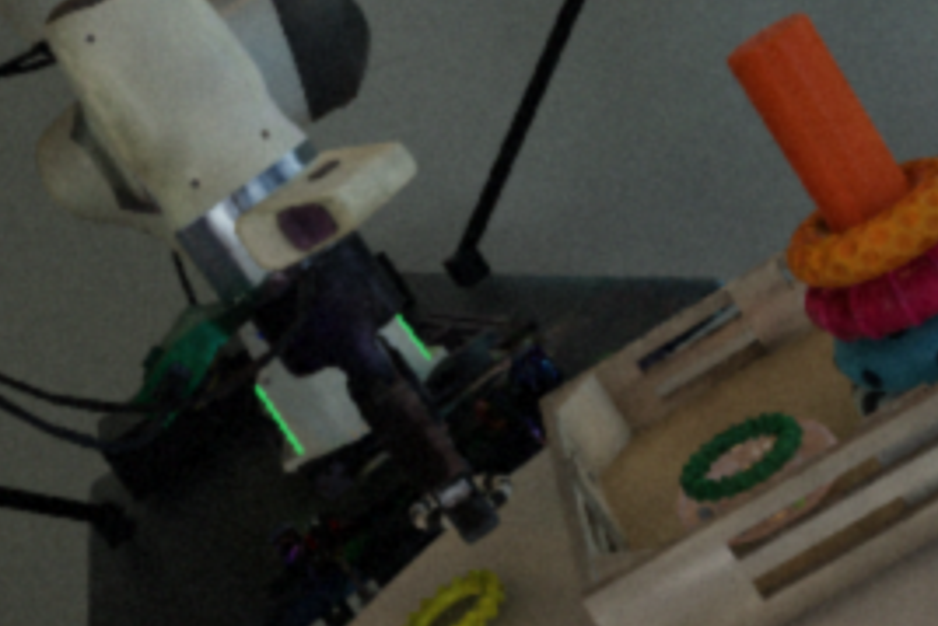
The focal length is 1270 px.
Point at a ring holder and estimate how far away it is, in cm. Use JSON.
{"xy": [831, 124], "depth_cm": 55.9}
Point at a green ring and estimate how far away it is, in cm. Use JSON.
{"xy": [722, 487], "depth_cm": 59.1}
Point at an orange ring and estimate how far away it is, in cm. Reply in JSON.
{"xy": [904, 232], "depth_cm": 54.4}
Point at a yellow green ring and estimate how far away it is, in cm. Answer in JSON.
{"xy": [453, 592], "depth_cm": 73.5}
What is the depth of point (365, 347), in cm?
65.7
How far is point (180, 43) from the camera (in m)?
0.629
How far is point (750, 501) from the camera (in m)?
0.516
